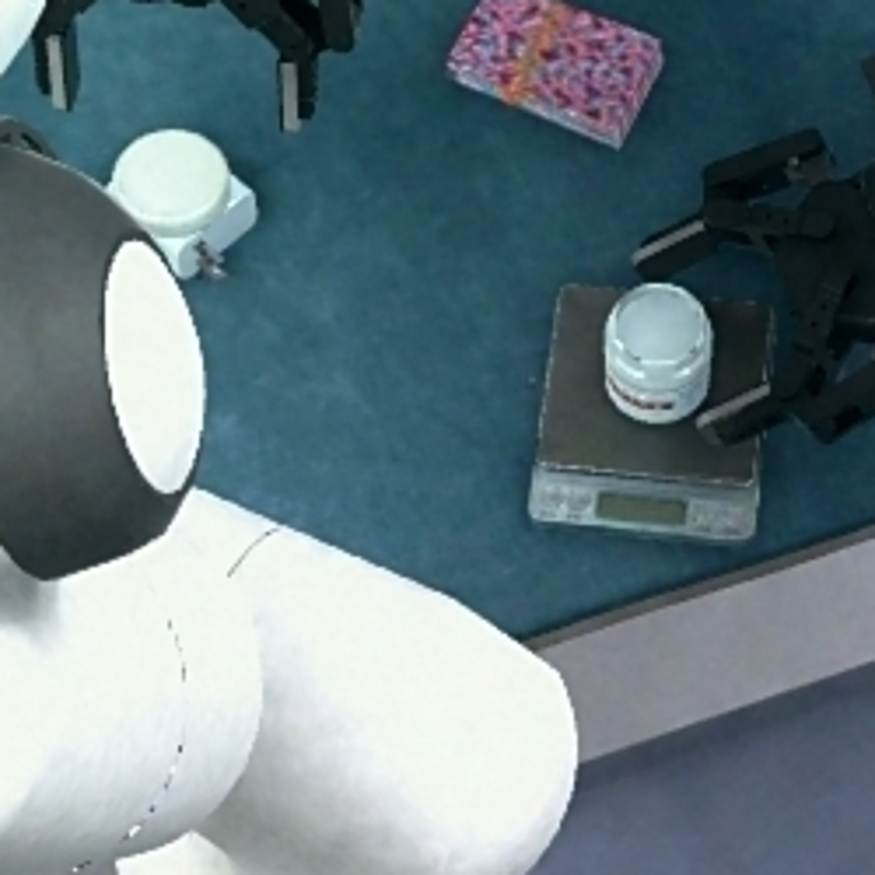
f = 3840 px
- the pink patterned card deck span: 0.10 metres
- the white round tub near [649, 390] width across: 0.05 metres
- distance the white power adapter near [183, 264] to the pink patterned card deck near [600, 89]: 0.22 metres
